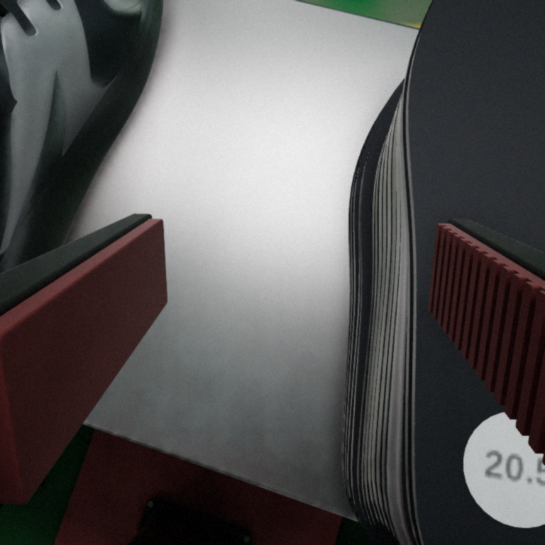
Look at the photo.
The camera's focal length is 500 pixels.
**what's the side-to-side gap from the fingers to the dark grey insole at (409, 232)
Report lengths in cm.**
About 3.5 centimetres to the right, I think.

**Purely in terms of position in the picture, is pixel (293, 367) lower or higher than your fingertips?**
In the picture, pixel (293, 367) appears lower than the fingertips.

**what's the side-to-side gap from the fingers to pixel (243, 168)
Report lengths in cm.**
About 2.5 centimetres to the left, I think.

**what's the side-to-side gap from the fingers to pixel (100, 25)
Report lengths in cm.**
About 8.4 centimetres to the left, I think.

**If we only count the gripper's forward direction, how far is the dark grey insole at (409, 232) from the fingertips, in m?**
Estimated 0.030 metres.

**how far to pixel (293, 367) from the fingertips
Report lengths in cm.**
Estimated at 11.5 centimetres.

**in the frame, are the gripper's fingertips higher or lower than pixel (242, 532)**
In the frame, the gripper's fingertips appear higher than pixel (242, 532).

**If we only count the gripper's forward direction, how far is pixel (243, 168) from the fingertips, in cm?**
Close to 13.2 centimetres.

